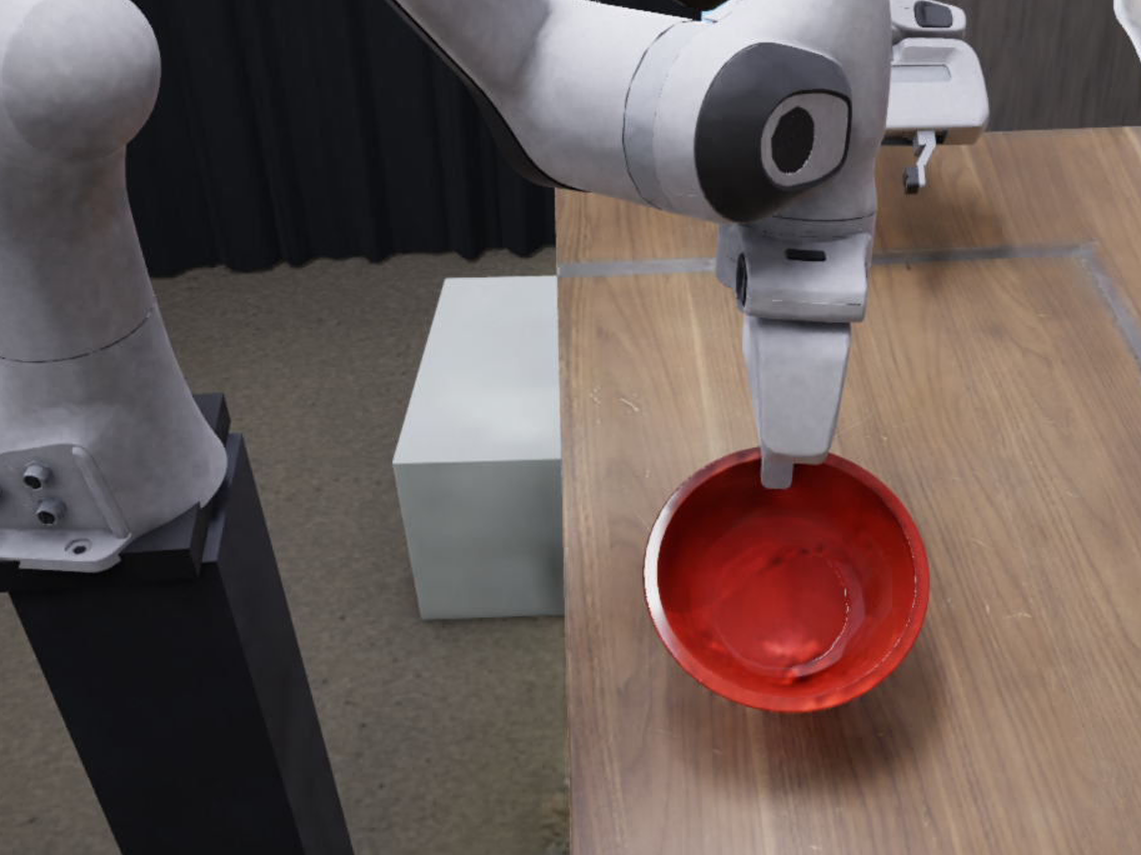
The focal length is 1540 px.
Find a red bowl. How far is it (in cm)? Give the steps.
Location: (792, 563)
Opposite edges: (642, 568), (929, 593)
Size in the image = √((929 − 642)² + (593 − 568)²) = 288 px
Real size ≈ 16.7 cm
Distance from the camera = focal length × real size / size in the image = 1540 × 16.7 / 288 = 89.3 cm
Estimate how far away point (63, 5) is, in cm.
77.3
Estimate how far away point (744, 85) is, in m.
0.723
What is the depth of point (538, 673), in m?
2.131
